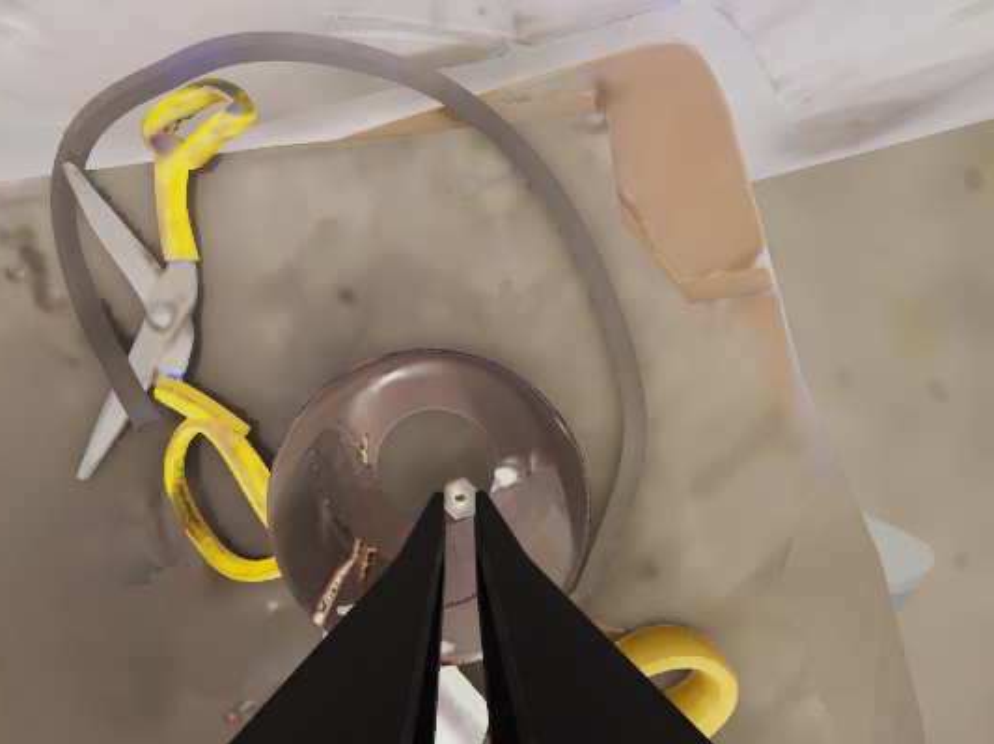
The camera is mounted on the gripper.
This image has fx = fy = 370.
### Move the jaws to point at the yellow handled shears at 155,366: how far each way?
Left by 12 cm, up by 2 cm

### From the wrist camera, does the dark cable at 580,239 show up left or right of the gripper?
Right

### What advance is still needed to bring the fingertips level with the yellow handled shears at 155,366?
6 cm

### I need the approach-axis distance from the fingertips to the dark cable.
8 cm

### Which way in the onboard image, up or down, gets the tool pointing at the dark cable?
Up

